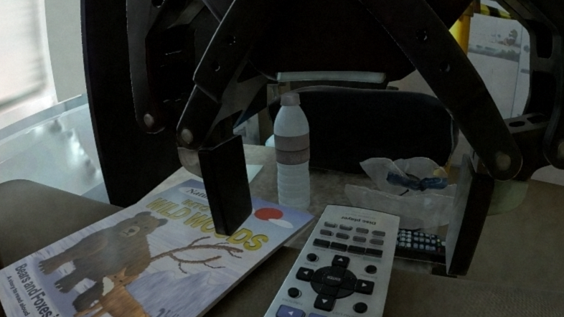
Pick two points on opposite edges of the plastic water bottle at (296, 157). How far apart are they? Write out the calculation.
Actual size ≈ 5.4 cm
Edge pixels: (275, 158), (309, 157)
Size in the image = √((309 - 275)² + (158 - 157)²) = 34 px
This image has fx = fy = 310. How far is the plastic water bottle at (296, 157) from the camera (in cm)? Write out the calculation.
Depth = focal length · actual size / size in the image = 310 · 5.4 / 34 = 49.2 cm
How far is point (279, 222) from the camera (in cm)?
25.3
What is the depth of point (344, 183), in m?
0.618
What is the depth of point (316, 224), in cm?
19.6
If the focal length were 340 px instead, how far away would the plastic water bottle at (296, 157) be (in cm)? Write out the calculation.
Depth = focal length · actual size / size in the image = 340 · 5.4 / 34 = 54.0 cm
